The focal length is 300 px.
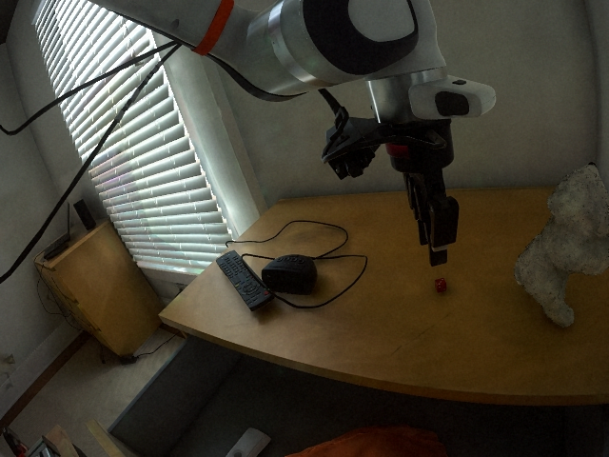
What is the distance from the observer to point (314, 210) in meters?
0.767

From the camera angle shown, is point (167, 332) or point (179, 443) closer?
point (179, 443)

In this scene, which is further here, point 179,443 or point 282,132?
point 282,132

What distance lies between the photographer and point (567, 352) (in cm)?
23.4

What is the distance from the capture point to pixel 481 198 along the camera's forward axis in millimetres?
573

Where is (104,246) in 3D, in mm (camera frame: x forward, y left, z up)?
(1499, 1160, -102)

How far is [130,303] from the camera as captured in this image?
162.5 cm

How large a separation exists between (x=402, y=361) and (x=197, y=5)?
43.0 cm

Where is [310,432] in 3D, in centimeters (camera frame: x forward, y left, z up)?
(47.9, -1.2, -37.9)

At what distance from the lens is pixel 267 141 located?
82.2 cm

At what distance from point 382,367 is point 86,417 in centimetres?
180.9

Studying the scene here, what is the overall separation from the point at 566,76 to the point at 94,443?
2.217 m

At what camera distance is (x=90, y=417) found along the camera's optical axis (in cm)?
116.8

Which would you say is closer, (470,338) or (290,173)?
(470,338)

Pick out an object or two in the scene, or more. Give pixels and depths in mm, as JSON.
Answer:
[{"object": "black box", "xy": [90, 223], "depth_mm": 1489}, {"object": "black electronics", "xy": [67, 240], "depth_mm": 1472}, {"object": "white teddy bear", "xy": [581, 188], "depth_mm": 200}, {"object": "wooden furniture", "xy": [56, 275], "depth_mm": 1232}]

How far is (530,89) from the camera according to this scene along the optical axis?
18.22 inches

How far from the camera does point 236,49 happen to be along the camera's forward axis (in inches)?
9.82

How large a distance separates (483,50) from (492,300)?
485 millimetres
